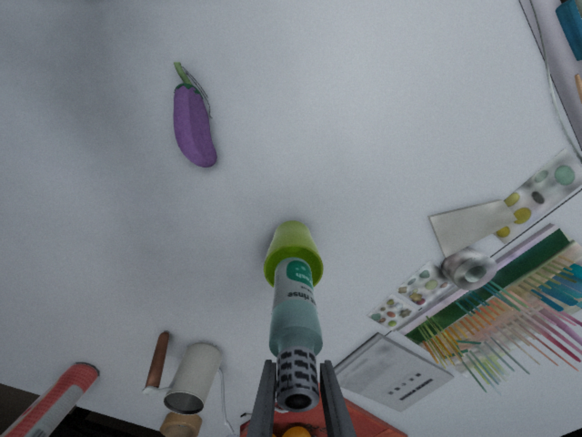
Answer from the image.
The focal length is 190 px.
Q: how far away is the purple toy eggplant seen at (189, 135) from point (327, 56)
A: 18.6 cm
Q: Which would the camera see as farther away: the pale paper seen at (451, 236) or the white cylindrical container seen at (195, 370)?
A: the white cylindrical container
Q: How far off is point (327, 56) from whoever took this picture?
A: 22.0 cm
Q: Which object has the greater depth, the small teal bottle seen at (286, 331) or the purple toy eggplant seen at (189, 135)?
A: the purple toy eggplant
